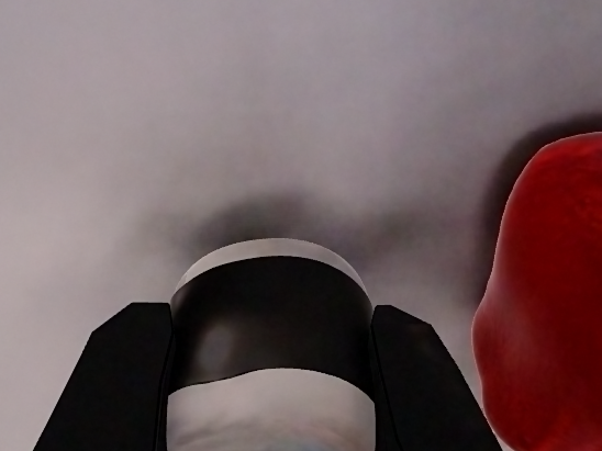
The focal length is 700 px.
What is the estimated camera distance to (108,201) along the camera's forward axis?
0.127m

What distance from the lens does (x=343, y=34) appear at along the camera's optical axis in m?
0.108

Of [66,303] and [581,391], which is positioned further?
[66,303]

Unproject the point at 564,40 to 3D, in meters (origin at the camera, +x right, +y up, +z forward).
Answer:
(0.041, 0.029, 0.111)

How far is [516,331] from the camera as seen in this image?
0.121m

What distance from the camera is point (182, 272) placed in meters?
0.141

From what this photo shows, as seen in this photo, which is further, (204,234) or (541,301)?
(204,234)

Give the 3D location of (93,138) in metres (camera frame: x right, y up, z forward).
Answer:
(-0.035, 0.015, 0.118)

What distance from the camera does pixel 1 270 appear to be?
0.138 metres

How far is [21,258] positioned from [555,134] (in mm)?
102

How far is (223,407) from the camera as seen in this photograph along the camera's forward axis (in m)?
0.095

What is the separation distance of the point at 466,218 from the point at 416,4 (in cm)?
4.6

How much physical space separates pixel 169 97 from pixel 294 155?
0.079ft

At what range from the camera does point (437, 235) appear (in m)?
0.137

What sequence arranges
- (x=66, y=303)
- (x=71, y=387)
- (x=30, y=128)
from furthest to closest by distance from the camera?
(x=66, y=303), (x=30, y=128), (x=71, y=387)

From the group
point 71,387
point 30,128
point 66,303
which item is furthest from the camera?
point 66,303

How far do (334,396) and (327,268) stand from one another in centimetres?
2.3

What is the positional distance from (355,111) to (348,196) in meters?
0.019

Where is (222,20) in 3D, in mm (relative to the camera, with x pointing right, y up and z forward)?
(-12, 31, 105)

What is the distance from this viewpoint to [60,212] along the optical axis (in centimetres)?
12.9

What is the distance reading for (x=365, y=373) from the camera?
0.338 ft

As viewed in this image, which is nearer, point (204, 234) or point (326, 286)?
point (326, 286)
